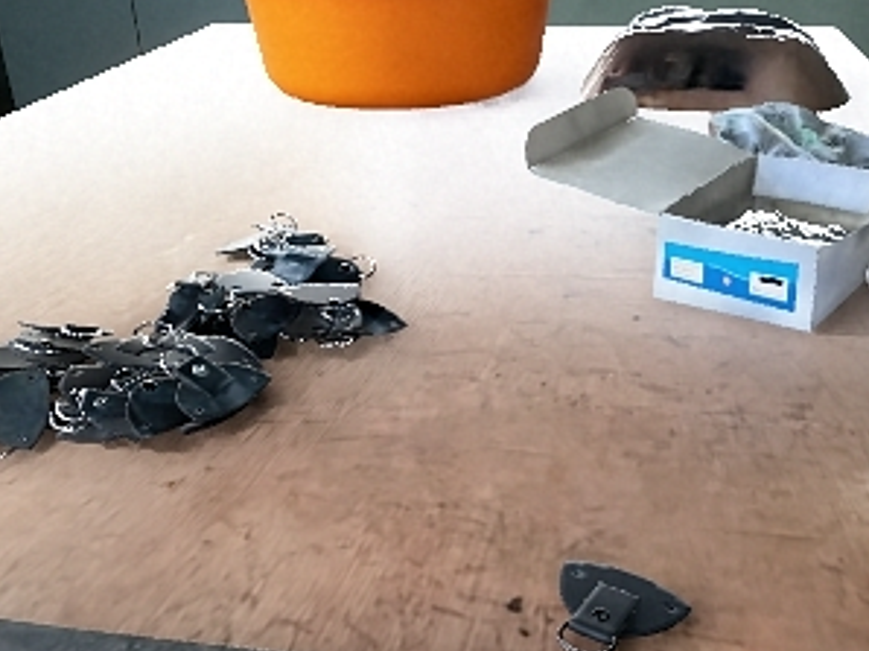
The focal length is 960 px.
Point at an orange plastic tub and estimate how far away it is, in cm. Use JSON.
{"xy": [485, 16], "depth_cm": 100.8}
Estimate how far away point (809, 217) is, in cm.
67.5
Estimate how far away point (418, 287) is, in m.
0.632
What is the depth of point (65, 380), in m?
0.503
